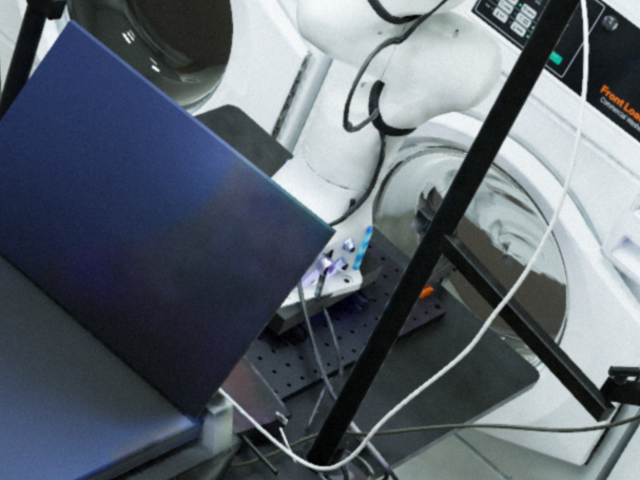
From the camera's viewpoint, is the point at (576, 422) closer in than the point at (18, 200)?
Answer: no
What is the distance between the camera and the point at (609, 304)? Answer in metres. No need to be exact.
Answer: about 3.1 m
distance from camera to the point at (419, 253)? Answer in metres. No need to be exact.
Answer: about 2.4 m
depth of the point at (419, 425)
Answer in metres. No need to be exact.
Answer: about 2.7 m
dist the point at (609, 304) to the point at (419, 425)? Answer in metres. No need to be exact.
Answer: about 0.5 m
I'd like the distance from the camera to the point at (505, 310). Answer in metres. No need to be exact.
Answer: about 2.3 m
Distance of the point at (497, 142) from camera < 1.1 m?
Answer: no
